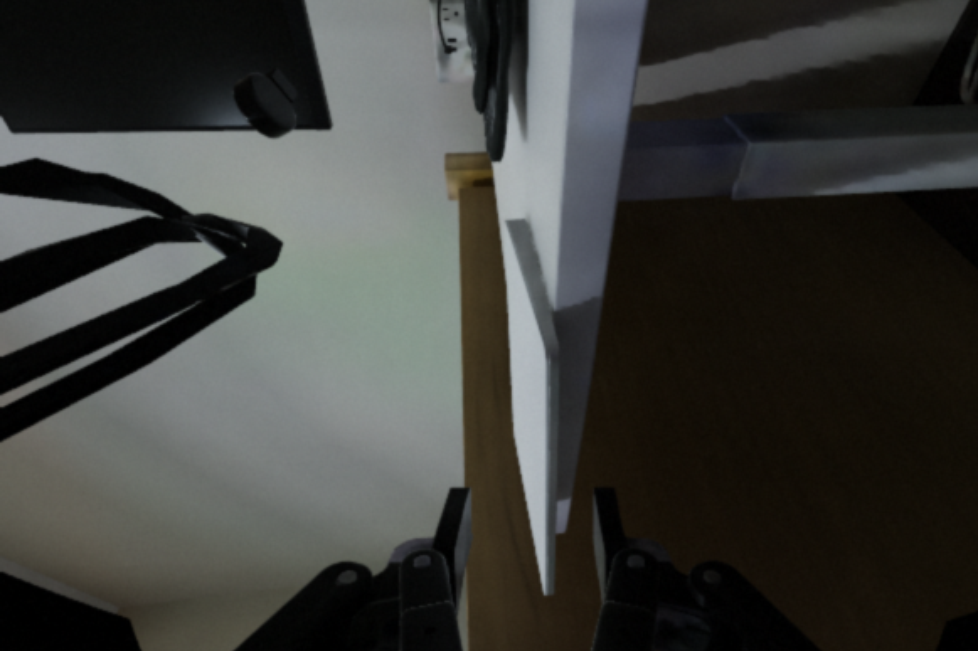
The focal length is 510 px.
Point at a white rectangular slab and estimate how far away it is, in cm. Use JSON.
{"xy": [546, 399], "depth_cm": 18.1}
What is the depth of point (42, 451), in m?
1.431
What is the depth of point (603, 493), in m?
0.175
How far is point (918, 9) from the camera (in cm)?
86.0
